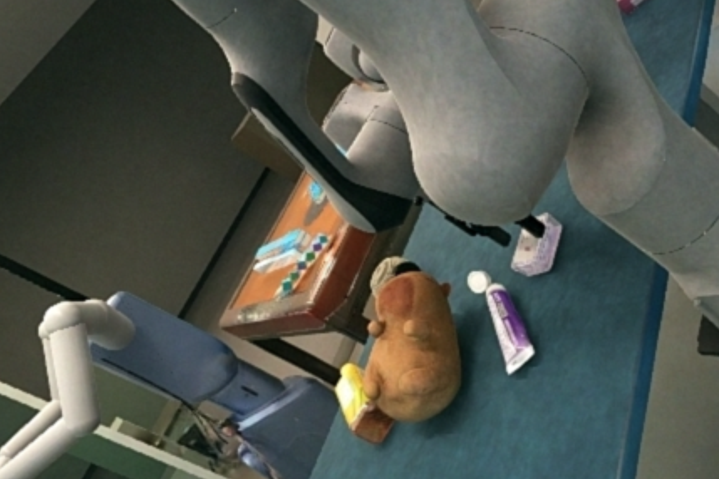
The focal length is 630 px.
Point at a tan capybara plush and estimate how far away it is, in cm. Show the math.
Location: (394, 379)
Endpoints: (411, 271), (411, 422)
Size in pixels = 422 - 271 = 151 px
Real size ~ 21.1 cm
Distance = focal length * real size / size in pixels = 630 * 21.1 / 151 = 88.0 cm
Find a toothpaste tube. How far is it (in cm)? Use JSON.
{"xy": [510, 344], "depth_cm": 85.0}
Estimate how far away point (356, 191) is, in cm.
69.0
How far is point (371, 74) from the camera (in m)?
1.01
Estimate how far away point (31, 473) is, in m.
1.49
